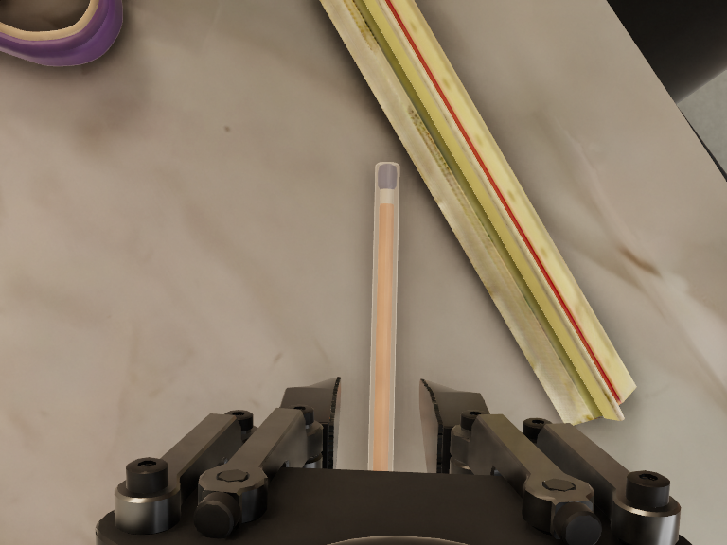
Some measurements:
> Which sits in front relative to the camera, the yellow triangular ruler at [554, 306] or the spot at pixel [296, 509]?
spot at pixel [296, 509]
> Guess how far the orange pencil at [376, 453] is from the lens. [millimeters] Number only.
253
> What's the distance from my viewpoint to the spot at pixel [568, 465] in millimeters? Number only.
149
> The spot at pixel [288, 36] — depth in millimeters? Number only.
270
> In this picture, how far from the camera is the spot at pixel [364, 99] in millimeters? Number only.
268
